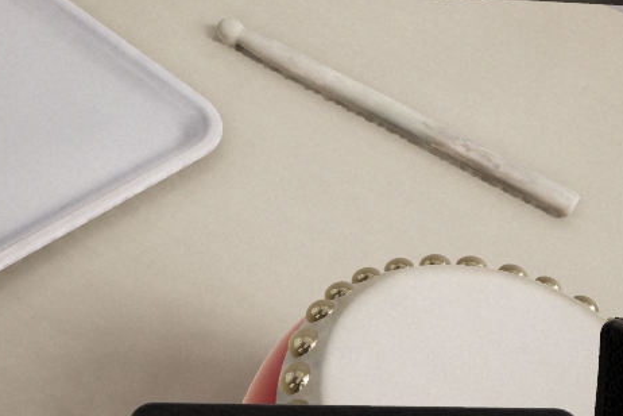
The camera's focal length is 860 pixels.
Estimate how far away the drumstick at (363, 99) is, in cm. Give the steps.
True size: about 22.5 cm
Endpoints: (217, 24), (574, 207)
Size in the image = sqrt((574 - 217)^2 + (207 - 24)^2) = 401 px
Depth = focal length * true size / size in the image = 860 * 22.5 / 401 = 48.3 cm
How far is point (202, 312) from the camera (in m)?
0.36
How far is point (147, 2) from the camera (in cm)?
54.1
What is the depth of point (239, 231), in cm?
40.3
